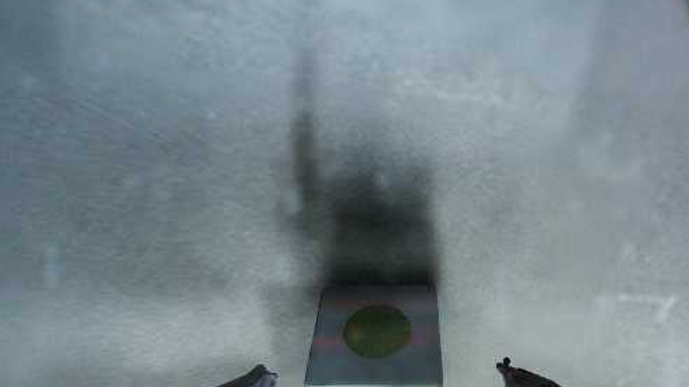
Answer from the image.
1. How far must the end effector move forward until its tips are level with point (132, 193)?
2.1 cm
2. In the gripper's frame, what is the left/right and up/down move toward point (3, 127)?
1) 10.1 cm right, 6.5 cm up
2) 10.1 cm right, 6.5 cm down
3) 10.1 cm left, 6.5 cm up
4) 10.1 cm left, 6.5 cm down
3
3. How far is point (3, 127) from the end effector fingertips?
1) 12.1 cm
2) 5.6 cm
1
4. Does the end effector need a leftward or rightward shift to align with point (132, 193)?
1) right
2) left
2
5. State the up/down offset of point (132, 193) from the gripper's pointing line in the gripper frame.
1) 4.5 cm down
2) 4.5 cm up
2
